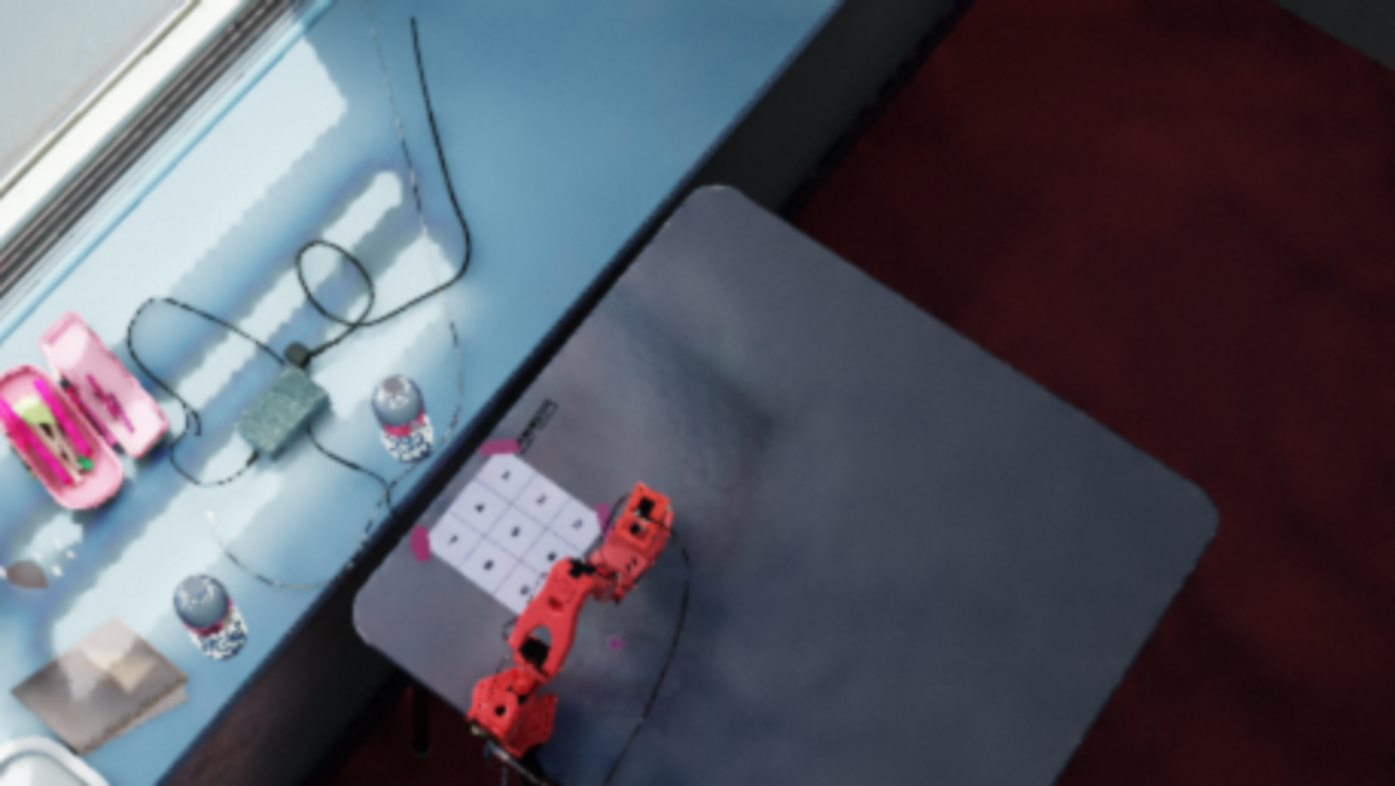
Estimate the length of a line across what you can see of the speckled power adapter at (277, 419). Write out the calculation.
Real span ≈ 12.6 cm
Edges: (252, 447), (315, 380)
Apparent span = √((315 - 252)² + (447 - 380)²) = 92 px
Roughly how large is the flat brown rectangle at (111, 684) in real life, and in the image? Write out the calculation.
Real span ≈ 16.2 cm
Edges: (51, 728), (158, 651)
Apparent span = √((158 - 51)² + (728 - 651)²) = 132 px
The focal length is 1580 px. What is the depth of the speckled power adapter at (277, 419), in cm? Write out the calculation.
Depth = focal length · real span / apparent span = 1580 · 12.6 / 92 = 216.4 cm
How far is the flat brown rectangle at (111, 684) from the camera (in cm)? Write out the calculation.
Depth = focal length · real span / apparent span = 1580 · 16.2 / 132 = 193.9 cm
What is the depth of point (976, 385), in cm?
219.3
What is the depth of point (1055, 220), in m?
3.137
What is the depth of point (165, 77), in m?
2.349
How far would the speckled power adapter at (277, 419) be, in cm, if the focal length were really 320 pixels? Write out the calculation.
Depth = focal length · real span / apparent span = 320 · 12.6 / 92 = 43.8 cm
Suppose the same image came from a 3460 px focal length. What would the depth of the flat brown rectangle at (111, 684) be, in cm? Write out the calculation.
Depth = focal length · real span / apparent span = 3460 · 16.2 / 132 = 424.6 cm
